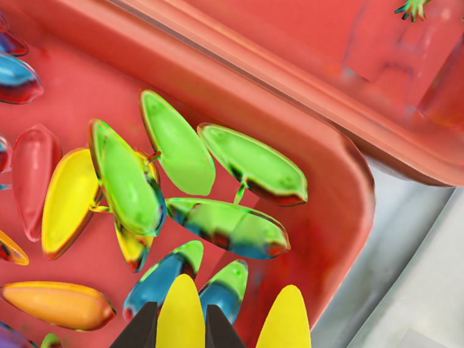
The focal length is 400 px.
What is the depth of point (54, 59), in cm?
17.0
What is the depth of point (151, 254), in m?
0.183
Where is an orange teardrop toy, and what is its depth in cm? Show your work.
Pixel: (84, 311)
Edges: (52, 324), (61, 282)
Size in the image = sqrt((61 - 52)^2 + (324 - 282)^2) = 43 px
Physical size: about 1.9 cm
Distance from the camera = focal length * physical size / size in the image = 400 * 1.9 / 43 = 17.7 cm
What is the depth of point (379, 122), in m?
0.130
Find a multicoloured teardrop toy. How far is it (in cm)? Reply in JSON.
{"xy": [11, 86], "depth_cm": 16.9}
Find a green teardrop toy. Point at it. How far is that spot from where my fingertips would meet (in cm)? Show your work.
Where the fingertips would meet: at (181, 320), depth: about 11.3 cm
Green teardrop toy: at (131, 175), depth: about 15.7 cm
Ahead = object depth - fingertip depth = 15.7 - 11.3 = 4.4 cm
Right of the fingertips: about -2.0 cm
Down from the fingertips: about -4.3 cm
Straight-line distance = sqrt(ahead^2 + right^2 + down^2) = sqrt(4.4^2 + (-2.0)^2 + (-4.3)^2) = 6.5 cm
